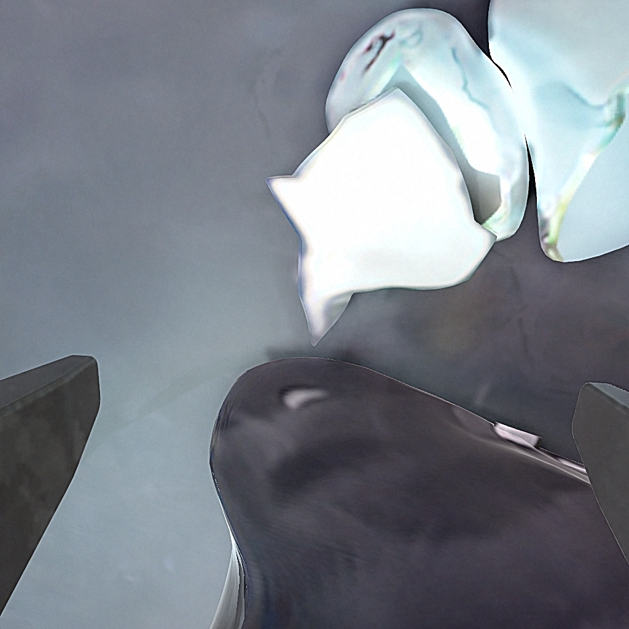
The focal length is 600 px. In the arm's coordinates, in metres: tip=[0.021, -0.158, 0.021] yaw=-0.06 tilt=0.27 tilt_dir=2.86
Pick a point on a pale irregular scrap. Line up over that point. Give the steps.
Pale irregular scrap: at (381, 167)
Spot straight below the gripper: (403, 279)
Offset right in the picture ~ -0.009 m
Offset up in the picture ~ 0.036 m
Picture right, in the arm's axes = (cos(yaw), sin(yaw)) = (cos(-0.06), sin(-0.06)) = (0.998, -0.060)
Picture up, in the arm's axes = (-sin(yaw), cos(yaw)) = (0.060, 0.998)
Move = offset right * picture right + offset up * picture up = -0.009 * (0.998, -0.060) + 0.036 * (0.060, 0.998) = (-0.007, 0.036) m
New position = tip + move = (0.021, -0.158) + (-0.007, 0.036) = (0.014, -0.122) m
Length of the move = sqrt((-0.007)**2 + 0.036**2) = 0.037 m
Already lined up (within 0.02 m)? 0.037 >= 0.02, so no
